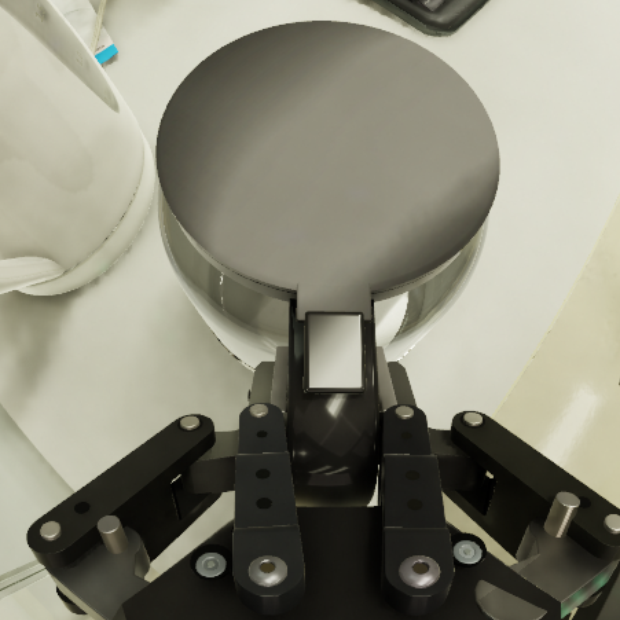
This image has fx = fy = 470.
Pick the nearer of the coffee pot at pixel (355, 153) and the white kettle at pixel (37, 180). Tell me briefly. The coffee pot is nearer the lens.
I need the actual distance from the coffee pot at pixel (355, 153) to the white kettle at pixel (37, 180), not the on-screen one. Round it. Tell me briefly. They're about 16 cm apart.
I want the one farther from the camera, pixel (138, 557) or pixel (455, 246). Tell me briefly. Pixel (455, 246), it's more distant.
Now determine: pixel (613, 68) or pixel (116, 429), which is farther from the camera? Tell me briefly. The farther one is pixel (613, 68).
